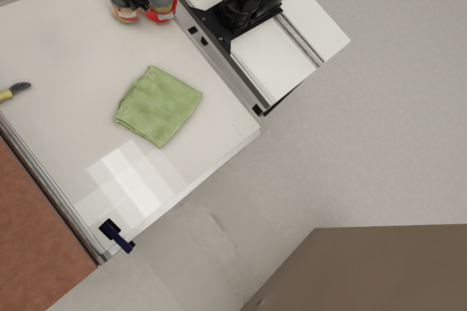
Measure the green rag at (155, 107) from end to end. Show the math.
Actual size ~ 16.3 cm
Edges: (139, 136), (173, 76)
Size in the image = sqrt((173 - 139)**2 + (136 - 76)**2) = 69 px
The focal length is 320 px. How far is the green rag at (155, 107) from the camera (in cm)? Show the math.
Depth = focal length * actual size / size in the image = 320 * 16.3 / 69 = 75.6 cm
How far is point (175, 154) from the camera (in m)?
0.730
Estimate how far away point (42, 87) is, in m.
0.689
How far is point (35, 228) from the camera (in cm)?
52.3
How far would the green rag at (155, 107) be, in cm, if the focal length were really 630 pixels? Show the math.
Depth = focal length * actual size / size in the image = 630 * 16.3 / 69 = 148.8 cm
